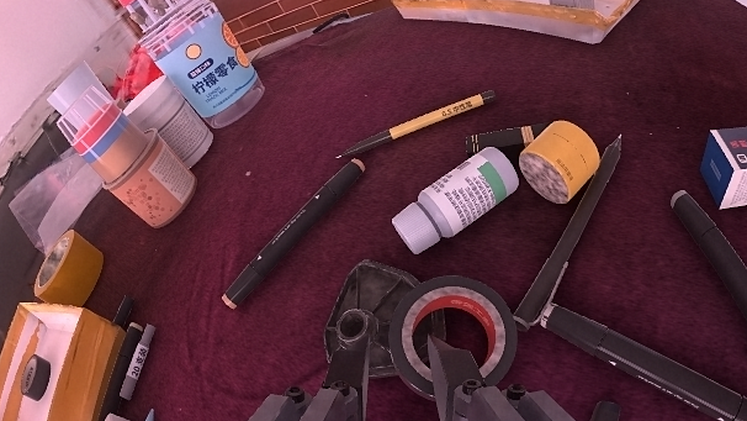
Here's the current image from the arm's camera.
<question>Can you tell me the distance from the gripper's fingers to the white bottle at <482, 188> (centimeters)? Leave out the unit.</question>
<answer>10.2</answer>
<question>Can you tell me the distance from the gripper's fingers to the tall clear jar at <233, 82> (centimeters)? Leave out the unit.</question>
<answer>41.5</answer>
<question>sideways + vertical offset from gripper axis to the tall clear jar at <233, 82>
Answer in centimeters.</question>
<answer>left 20.0, up 20.4</answer>
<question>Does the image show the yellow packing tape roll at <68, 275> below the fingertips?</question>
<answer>no</answer>
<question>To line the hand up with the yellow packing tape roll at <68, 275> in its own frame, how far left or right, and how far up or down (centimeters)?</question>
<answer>left 39.4, down 2.6</answer>
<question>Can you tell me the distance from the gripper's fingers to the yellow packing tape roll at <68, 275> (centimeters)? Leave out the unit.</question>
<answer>43.7</answer>
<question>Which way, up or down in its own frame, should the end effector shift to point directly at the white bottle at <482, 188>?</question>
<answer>up</answer>
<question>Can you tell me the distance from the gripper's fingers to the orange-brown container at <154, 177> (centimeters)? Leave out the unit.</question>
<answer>32.8</answer>
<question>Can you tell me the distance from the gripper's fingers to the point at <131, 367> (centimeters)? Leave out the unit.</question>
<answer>25.1</answer>
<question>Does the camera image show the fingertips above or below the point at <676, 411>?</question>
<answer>above</answer>
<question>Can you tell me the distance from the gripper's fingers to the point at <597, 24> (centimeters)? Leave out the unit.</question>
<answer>32.7</answer>
